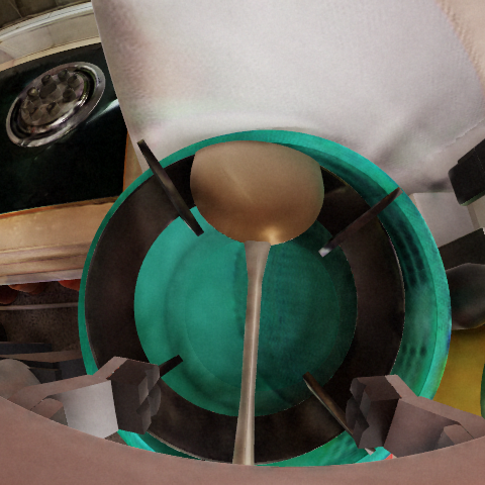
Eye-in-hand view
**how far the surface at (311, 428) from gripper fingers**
0.142 m

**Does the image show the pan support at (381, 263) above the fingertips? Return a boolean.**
true

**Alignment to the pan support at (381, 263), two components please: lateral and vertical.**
0.097 m right and 0.025 m up

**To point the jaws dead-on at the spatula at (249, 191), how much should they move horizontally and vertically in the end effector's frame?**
0.006 m left and 0.074 m up

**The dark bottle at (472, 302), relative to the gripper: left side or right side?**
right

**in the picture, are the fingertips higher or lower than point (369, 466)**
higher

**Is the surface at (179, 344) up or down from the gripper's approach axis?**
down

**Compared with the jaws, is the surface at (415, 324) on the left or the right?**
right

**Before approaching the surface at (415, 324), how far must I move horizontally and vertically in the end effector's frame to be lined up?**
0.125 m right and 0.023 m down

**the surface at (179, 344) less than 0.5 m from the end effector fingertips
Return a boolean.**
true

